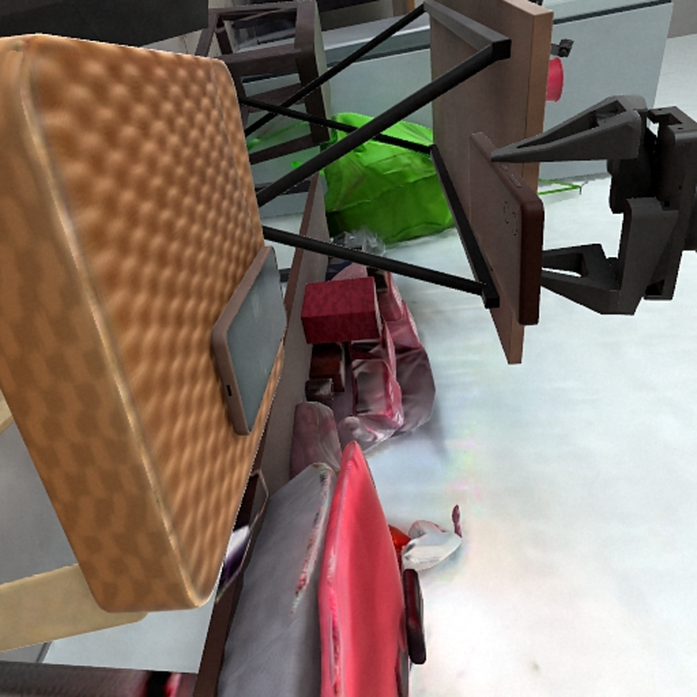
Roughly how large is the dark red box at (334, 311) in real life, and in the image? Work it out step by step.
True size ≈ 13.7 cm
Endpoints: (300, 315), (378, 307)
Size in the image = √((378 − 300)² + (315 − 307)²) = 78 px
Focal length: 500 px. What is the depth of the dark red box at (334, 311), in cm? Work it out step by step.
Depth = focal length × true size ÷ size in the image = 500 × 13.7 ÷ 78 = 87.8 cm
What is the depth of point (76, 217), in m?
0.179
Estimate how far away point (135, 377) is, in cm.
20.9
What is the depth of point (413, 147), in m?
1.171
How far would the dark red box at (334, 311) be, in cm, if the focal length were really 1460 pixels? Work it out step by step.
Depth = focal length × true size ÷ size in the image = 1460 × 13.7 ÷ 78 = 256.4 cm
